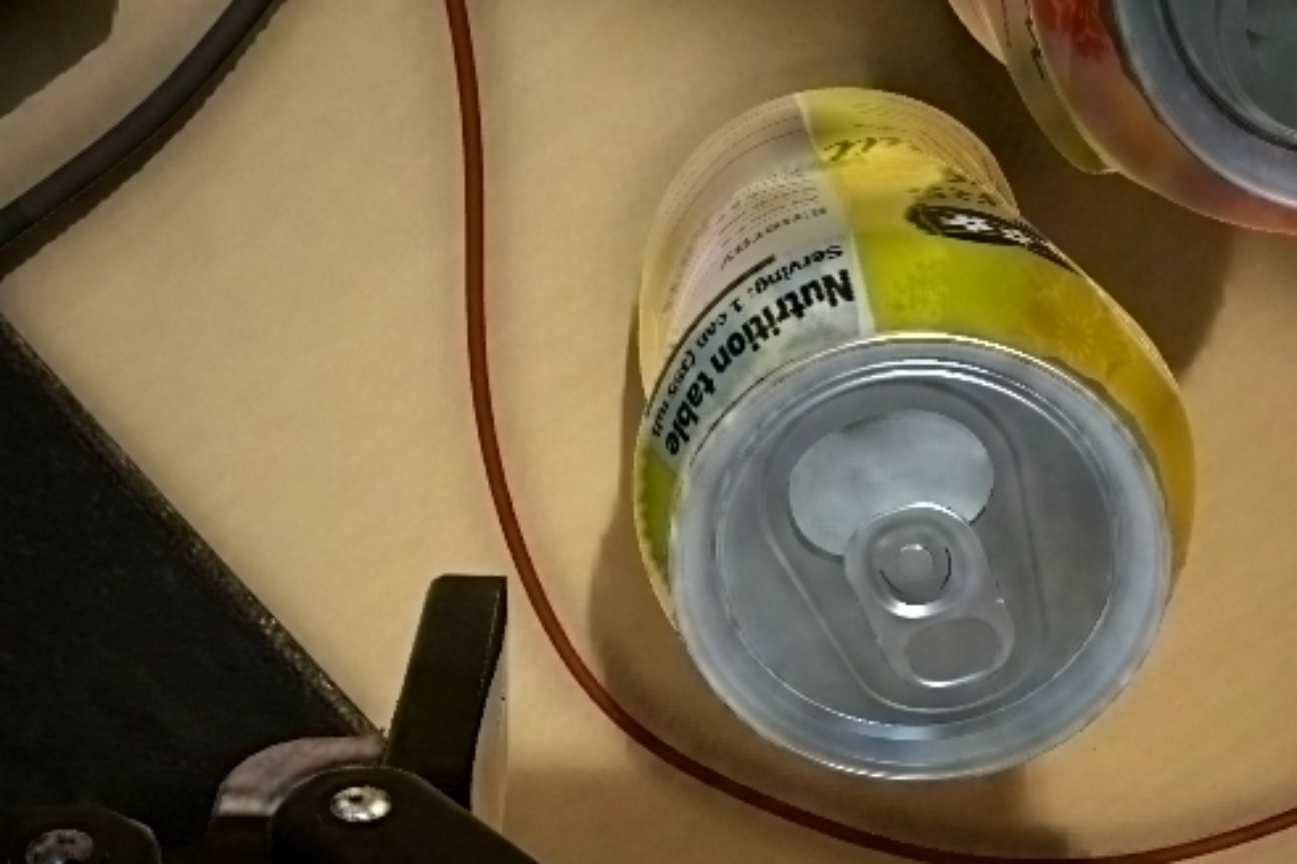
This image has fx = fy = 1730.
A gripper closing on the yellow soda can at [878, 379] needs an opening of about six centimetres.
The distance from the camera to the mouse cable at [497, 487] comes out to thirty-one centimetres.
From the camera's viewpoint, the closer of the keyboard cable at [130, 136] and the yellow soda can at [878, 379] is the yellow soda can.
